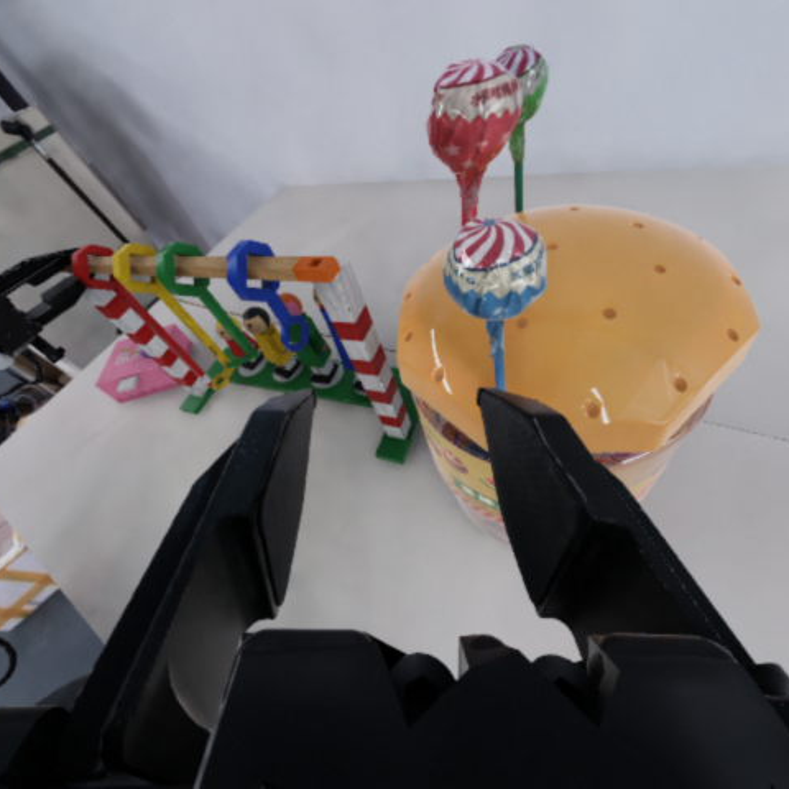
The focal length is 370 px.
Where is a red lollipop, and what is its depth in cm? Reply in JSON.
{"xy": [472, 92], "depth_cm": 9.8}
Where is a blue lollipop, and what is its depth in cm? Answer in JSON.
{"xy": [479, 281], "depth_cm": 9.0}
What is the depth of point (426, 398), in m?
0.178
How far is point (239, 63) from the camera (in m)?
0.718
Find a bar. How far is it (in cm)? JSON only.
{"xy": [303, 267], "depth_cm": 20.6}
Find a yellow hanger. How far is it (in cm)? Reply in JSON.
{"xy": [120, 270], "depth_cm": 27.6}
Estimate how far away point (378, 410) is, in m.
0.345
